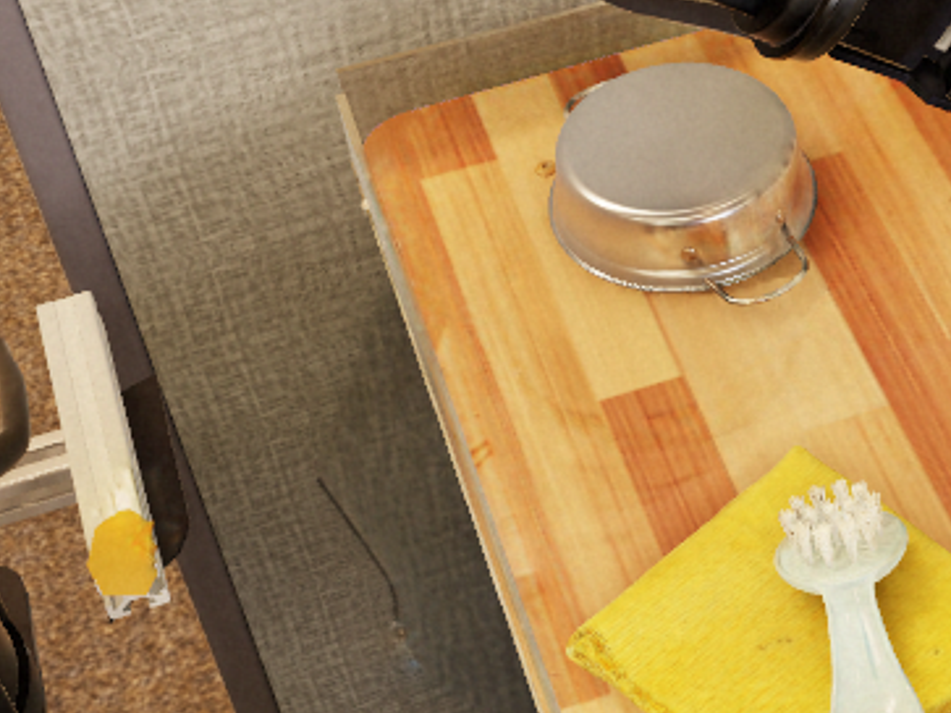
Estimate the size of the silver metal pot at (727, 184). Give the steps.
Physical size ≈ 9.3 cm
Edge pixels: (555, 160), (816, 198)
Apparent size = √((816 - 555)² + (198 - 160)²) = 264 px
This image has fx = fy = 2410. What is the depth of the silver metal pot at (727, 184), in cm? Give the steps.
Distance from the camera = focal length × physical size / apparent size = 2410 × 9.3 / 264 = 84.9 cm
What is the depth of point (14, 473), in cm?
82.6
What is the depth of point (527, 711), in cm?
119.9
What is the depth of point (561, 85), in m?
0.92
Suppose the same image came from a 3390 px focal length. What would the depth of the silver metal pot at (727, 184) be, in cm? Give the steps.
Distance from the camera = focal length × physical size / apparent size = 3390 × 9.3 / 264 = 119.4 cm
